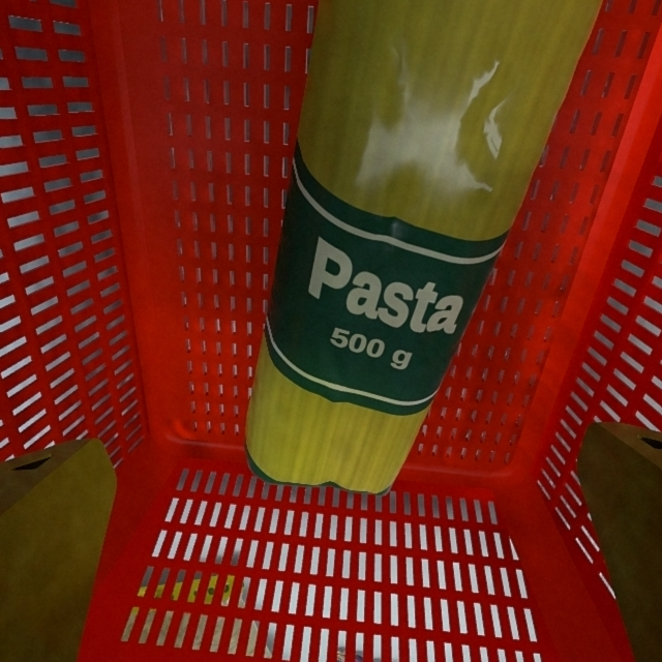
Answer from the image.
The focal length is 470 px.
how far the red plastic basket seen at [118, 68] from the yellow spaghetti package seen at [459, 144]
roughly 12.2 cm

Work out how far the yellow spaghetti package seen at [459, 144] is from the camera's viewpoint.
Somewhere near 14.2 cm.

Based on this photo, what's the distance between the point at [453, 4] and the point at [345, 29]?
Looks like 3.0 cm.

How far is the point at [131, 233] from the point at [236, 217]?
Looks like 4.4 cm.

